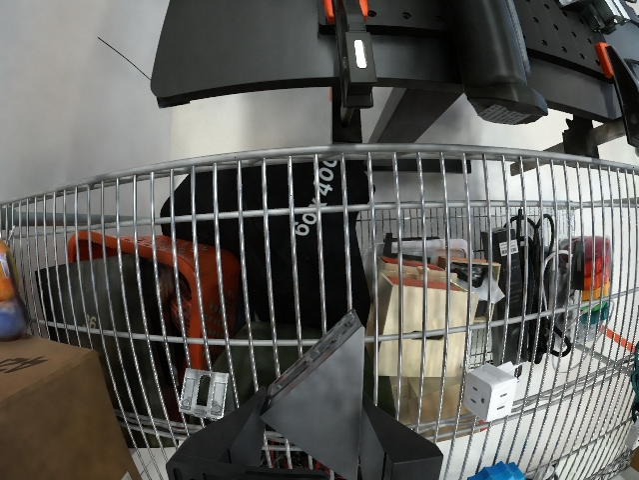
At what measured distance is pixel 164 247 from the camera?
0.45m

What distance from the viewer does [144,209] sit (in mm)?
772

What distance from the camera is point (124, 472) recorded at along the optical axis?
20.9cm

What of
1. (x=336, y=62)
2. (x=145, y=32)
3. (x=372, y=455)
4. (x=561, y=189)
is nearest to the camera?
(x=372, y=455)

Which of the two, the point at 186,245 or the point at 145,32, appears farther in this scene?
the point at 145,32

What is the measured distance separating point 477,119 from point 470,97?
3.057ft

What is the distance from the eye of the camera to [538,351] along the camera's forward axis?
23.83 inches

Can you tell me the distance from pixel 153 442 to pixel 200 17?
1.611 ft

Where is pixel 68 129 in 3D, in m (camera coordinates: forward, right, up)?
(0.447, -0.533, 0.234)

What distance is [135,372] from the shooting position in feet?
1.06

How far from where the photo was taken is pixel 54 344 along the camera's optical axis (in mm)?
219

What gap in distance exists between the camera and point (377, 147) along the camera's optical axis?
213 mm

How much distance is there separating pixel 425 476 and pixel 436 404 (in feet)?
1.36

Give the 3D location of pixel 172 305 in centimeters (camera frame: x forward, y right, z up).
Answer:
(38.9, -21.2, -9.4)

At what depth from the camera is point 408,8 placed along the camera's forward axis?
0.17 metres

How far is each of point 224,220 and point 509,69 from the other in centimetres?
50.3

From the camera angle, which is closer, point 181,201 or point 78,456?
point 78,456
